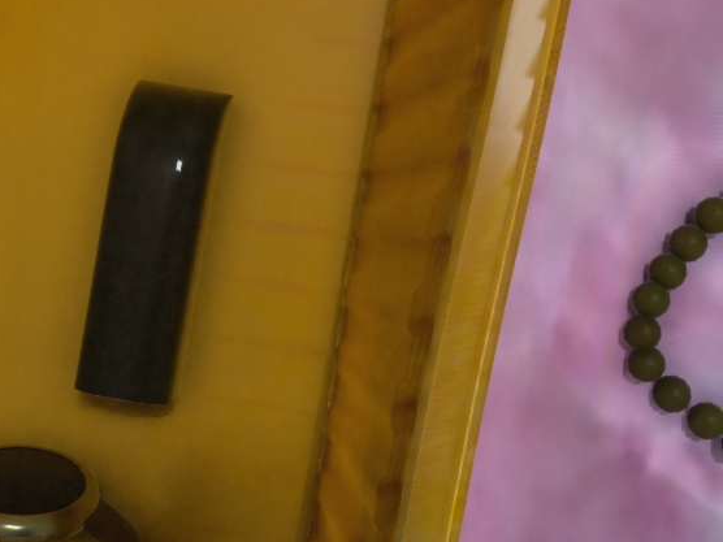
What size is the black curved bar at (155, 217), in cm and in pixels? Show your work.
True size ~ 7.0 cm
Edge pixels: (122, 400), (180, 86)
Apparent size = sqrt((180 - 122)**2 + (400 - 86)**2) = 319 px
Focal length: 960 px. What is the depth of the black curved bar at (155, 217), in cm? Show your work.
Depth = focal length * true size / apparent size = 960 * 7.0 / 319 = 21.1 cm
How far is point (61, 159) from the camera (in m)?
0.23
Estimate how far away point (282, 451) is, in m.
0.23
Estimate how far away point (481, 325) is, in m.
0.16
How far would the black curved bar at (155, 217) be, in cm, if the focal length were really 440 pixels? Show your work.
Depth = focal length * true size / apparent size = 440 * 7.0 / 319 = 9.7 cm
